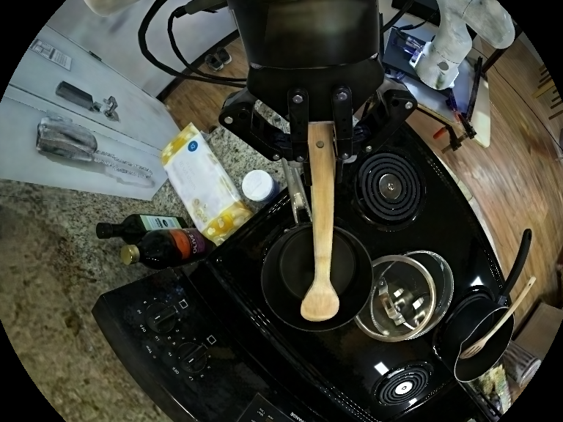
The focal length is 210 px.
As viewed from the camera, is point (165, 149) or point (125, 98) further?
point (125, 98)

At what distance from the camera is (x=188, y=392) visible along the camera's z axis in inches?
7.15

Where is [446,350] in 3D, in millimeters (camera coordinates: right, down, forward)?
(382, 322, 292)

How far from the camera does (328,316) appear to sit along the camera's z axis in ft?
0.97

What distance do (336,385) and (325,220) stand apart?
0.48 m

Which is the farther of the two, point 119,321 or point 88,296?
point 88,296

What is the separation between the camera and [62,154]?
0.972ft

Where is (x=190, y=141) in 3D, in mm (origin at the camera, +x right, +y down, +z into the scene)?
(-242, -187, 498)

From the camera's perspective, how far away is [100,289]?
0.24 meters

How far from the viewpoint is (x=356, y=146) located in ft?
0.49

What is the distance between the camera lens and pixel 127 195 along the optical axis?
497 millimetres

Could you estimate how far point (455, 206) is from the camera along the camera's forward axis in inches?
14.42

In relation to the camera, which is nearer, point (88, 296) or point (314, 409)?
point (88, 296)

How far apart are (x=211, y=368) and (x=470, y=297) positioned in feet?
1.90

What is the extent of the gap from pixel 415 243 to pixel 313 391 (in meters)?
0.42

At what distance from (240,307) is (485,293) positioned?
64.7 cm

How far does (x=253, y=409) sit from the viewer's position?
0.702ft
